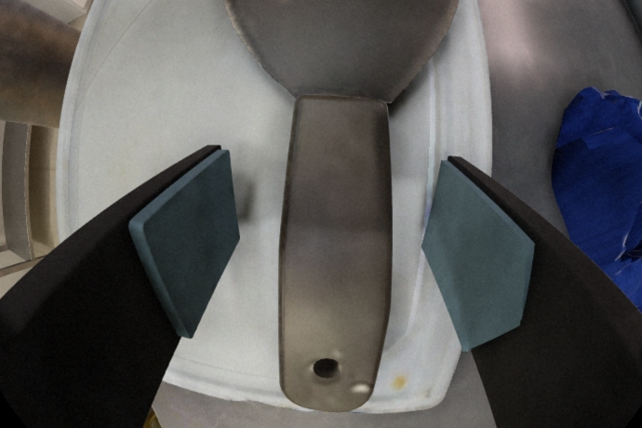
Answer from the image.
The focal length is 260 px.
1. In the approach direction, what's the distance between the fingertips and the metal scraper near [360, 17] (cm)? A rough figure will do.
Estimated 2 centimeters.
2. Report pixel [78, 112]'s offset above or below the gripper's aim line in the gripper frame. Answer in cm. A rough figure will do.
It's 3 centimeters up.
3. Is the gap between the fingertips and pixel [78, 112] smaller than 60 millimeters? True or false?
False.
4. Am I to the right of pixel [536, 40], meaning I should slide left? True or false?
False.
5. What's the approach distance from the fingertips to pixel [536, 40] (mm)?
About 48 millimeters along the axis.
